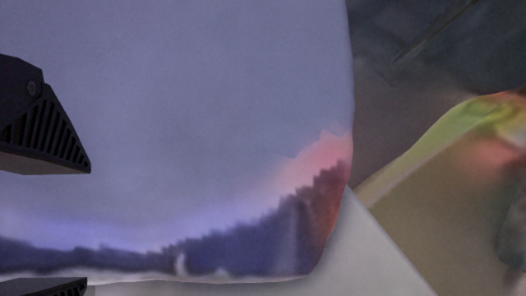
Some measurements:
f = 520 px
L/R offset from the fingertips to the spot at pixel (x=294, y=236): right: 9.3 centimeters
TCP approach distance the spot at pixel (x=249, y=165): 6.1 centimeters
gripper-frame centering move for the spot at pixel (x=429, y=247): right: 24.0 centimeters; down: 2.5 centimeters
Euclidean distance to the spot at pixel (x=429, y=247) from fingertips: 44.0 centimeters
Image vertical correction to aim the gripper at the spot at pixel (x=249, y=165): up
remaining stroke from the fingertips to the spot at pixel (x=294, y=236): 6.3 centimeters
